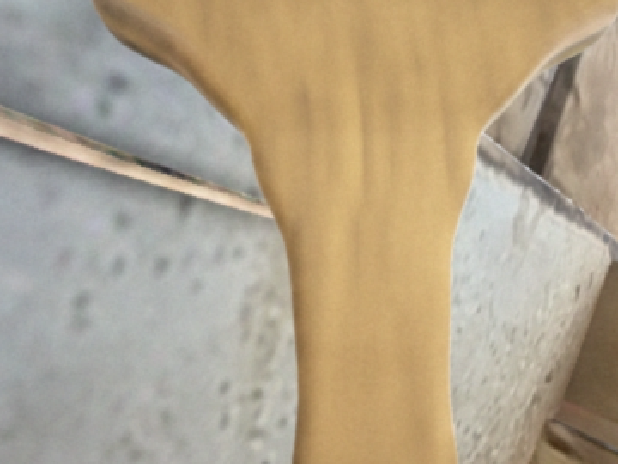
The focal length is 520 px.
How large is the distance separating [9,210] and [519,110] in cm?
26.7

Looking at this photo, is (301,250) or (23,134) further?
(23,134)

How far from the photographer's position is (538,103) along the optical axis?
0.322m

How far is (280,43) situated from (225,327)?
12.4 centimetres

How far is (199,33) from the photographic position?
0.338 feet

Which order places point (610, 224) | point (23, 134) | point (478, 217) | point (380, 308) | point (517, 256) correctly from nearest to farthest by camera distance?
point (380, 308) < point (23, 134) < point (478, 217) < point (517, 256) < point (610, 224)

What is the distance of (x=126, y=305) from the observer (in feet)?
0.577

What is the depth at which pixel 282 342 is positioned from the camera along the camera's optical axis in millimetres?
219

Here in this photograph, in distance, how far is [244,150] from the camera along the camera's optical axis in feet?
0.632

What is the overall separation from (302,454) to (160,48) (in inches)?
3.09

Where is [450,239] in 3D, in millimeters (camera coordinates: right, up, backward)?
(25, -1, -89)

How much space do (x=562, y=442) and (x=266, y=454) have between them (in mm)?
306

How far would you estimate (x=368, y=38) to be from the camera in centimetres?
10.0

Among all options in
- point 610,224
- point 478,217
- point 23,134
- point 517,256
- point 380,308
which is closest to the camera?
point 380,308

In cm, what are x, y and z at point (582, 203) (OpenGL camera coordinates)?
(21.8, 2.3, -39.3)

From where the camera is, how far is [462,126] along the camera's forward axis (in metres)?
0.095

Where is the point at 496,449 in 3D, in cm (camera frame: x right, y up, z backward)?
(14.3, -16.6, -36.9)

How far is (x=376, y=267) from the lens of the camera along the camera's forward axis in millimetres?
88

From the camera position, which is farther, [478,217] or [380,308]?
[478,217]

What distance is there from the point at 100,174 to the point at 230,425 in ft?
0.353

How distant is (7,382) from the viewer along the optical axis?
0.521 ft

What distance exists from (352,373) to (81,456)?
13.2 cm
